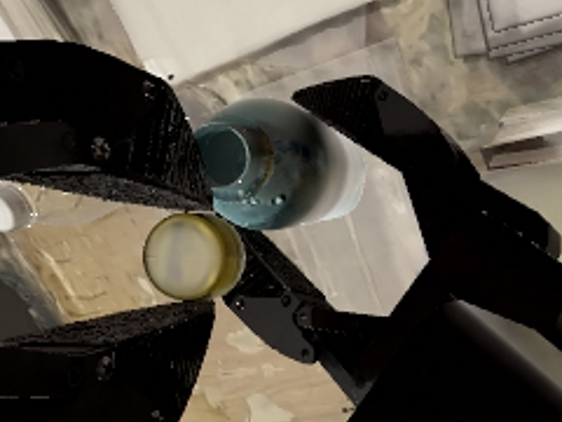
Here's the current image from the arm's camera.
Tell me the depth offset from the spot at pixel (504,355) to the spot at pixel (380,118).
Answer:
16.7 cm
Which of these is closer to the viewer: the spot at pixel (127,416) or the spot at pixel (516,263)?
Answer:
the spot at pixel (127,416)
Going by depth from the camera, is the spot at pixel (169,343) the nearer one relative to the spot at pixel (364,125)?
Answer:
yes
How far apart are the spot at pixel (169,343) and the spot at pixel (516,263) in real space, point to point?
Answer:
10.4 cm
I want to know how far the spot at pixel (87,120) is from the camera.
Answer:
13.3 cm
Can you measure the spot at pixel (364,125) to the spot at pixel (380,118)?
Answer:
0.8 cm
